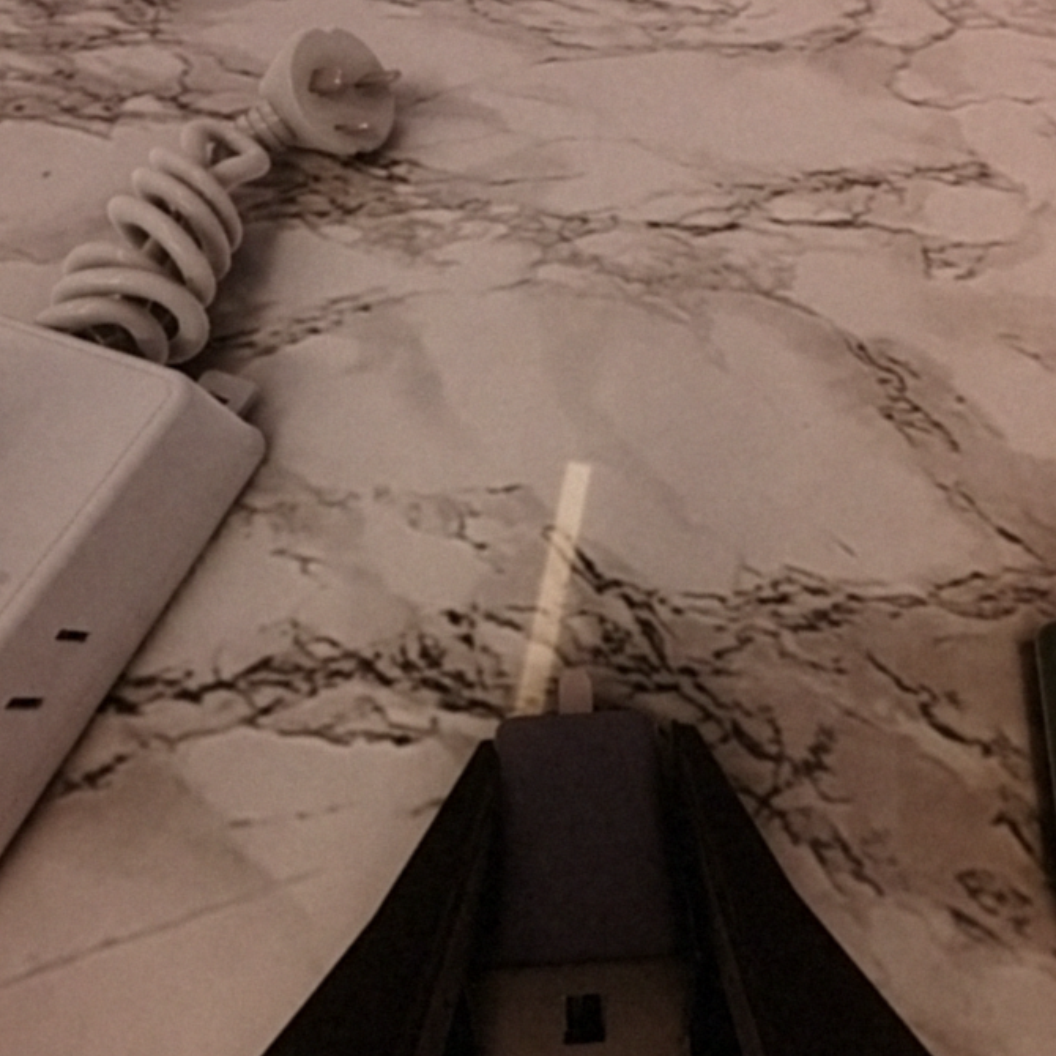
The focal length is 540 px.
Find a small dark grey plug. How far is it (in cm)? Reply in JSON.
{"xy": [610, 861], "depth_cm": 7.0}
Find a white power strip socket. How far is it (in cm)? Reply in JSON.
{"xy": [79, 467], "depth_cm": 10.6}
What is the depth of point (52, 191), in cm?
17.8
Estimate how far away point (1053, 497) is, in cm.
14.0
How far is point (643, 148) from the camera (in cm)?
19.1
